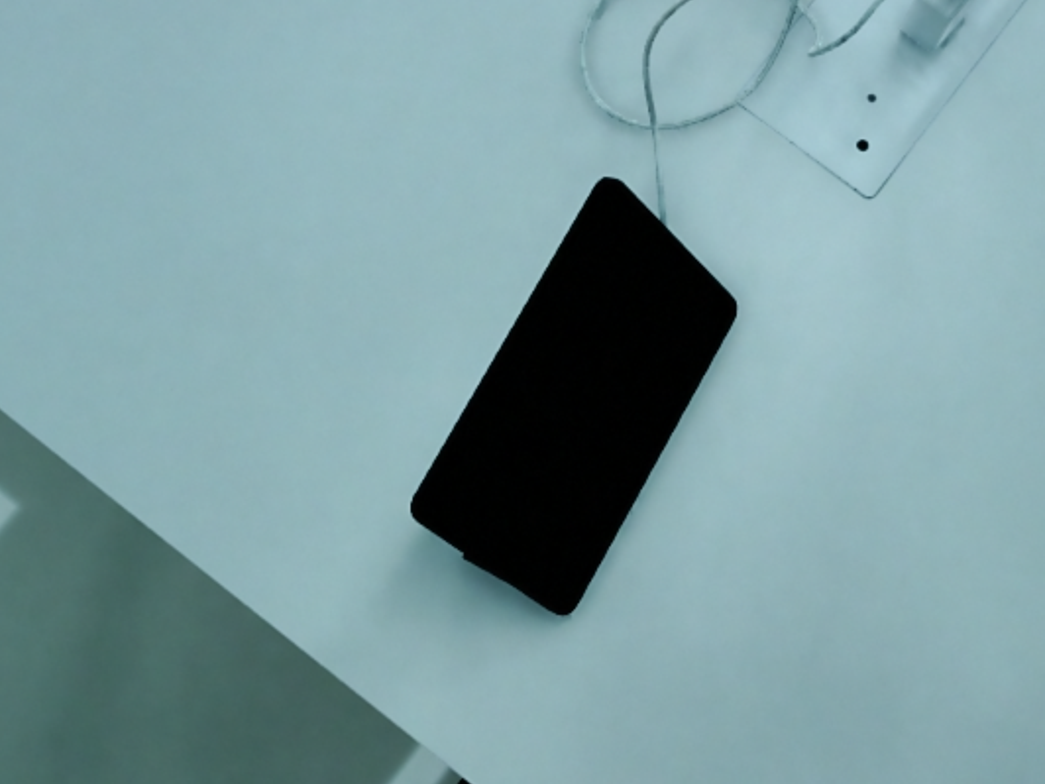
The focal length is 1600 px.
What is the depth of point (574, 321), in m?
0.925
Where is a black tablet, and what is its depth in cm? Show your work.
Position in the image: (641, 342)
Edges: (484, 569), (677, 238)
Size in the image = √((677 − 484)² + (569 − 238)²) = 383 px
True size ≈ 23.2 cm
Depth = focal length × true size ÷ size in the image = 1600 × 23.2 ÷ 383 = 96.9 cm
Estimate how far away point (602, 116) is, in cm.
105.1
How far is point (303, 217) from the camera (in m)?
1.029
